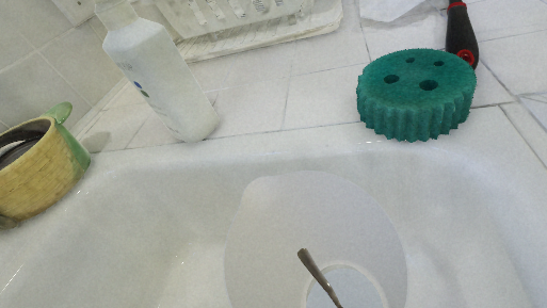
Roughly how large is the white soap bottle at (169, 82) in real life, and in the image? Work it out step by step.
Actual span ~ 13.8 cm
Endpoints: (124, 26), (209, 132)
Span in the image = sqrt((209 - 124)**2 + (132 - 26)**2) = 136 px
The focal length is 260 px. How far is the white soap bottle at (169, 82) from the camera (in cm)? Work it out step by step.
Distance from the camera = focal length * actual span / span in the image = 260 * 13.8 / 136 = 26.4 cm
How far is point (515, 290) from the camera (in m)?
0.166
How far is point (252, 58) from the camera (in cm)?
44.7
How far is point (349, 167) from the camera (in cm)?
26.3
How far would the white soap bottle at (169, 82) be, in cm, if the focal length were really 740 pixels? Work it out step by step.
Distance from the camera = focal length * actual span / span in the image = 740 * 13.8 / 136 = 75.1 cm
